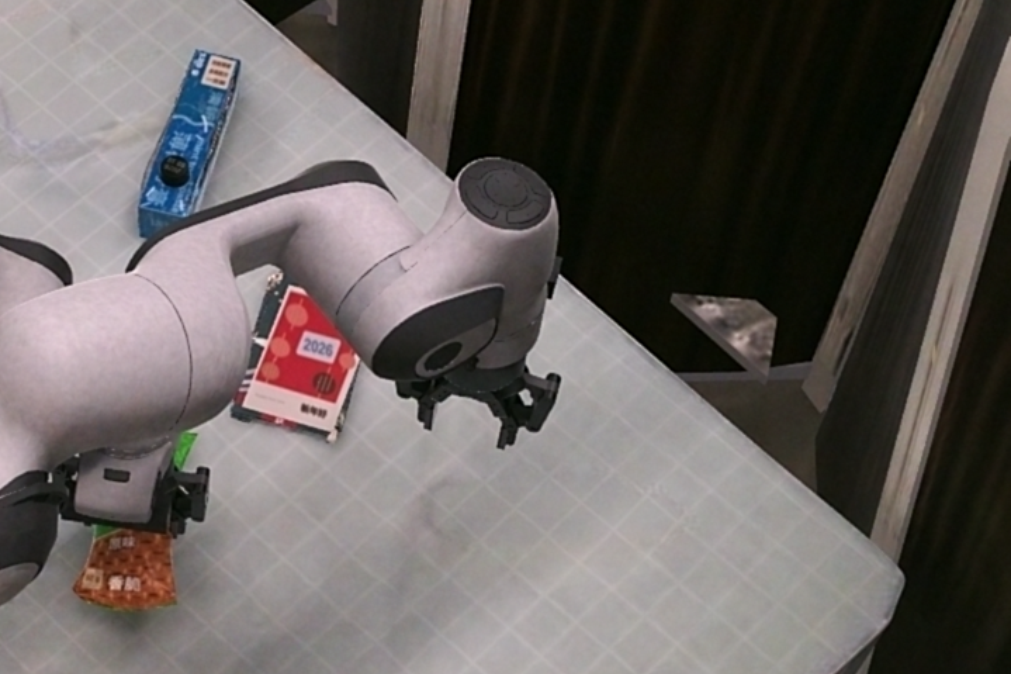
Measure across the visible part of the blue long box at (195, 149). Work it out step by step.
True span: about 6.0 cm
Edge pixels: (159, 137), (216, 157)
Span in the image = sqrt((216 - 159)^2 + (157 - 137)^2) = 60 px
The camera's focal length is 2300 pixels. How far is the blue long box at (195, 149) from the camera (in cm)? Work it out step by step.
Distance = focal length * true span / span in the image = 2300 * 6.0 / 60 = 230.0 cm
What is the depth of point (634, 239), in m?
2.767
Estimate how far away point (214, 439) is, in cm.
217.7
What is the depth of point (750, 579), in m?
2.105
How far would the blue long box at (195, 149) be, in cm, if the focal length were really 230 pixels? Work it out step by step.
Distance = focal length * true span / span in the image = 230 * 6.0 / 60 = 23.0 cm
